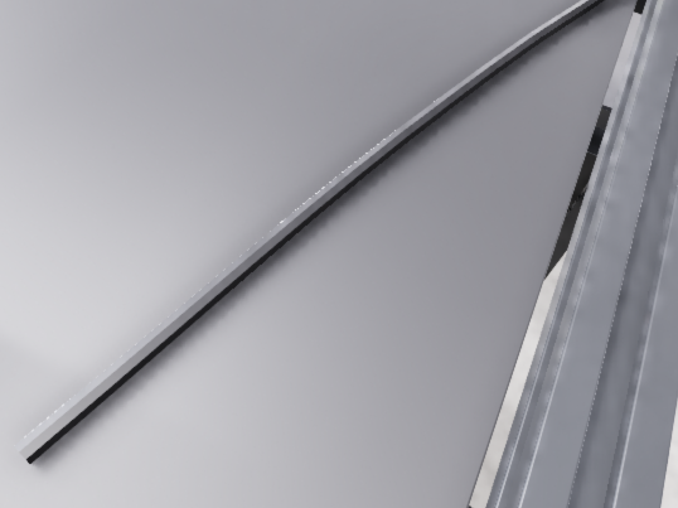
* **lens-to-spot at (216,39) distance (cm):** 25
* **proximity winner the spot at (296,243) vs the spot at (609,494):** spot at (609,494)
* **the spot at (216,39) ↔ the spot at (197,136) distance (cm):** 5
* **the spot at (160,52) camera range (cm):** 24
* **camera depth of the spot at (197,136) (cm):** 22
